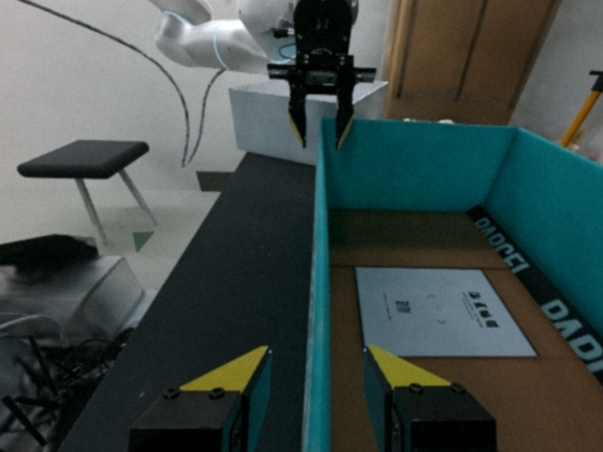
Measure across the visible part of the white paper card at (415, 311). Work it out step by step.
Actual size ≈ 16.8 cm
Edges: (357, 311), (509, 311)
Size in pixels = 509 - 357 = 152 px
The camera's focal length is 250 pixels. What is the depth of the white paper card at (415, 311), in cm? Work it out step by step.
Depth = focal length · actual size / size in pixels = 250 · 16.8 / 152 = 27.6 cm
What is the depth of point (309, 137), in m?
0.551
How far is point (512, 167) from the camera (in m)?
0.372
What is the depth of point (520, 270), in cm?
32.3
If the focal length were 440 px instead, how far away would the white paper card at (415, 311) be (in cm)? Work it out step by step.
Depth = focal length · actual size / size in pixels = 440 · 16.8 / 152 = 48.6 cm
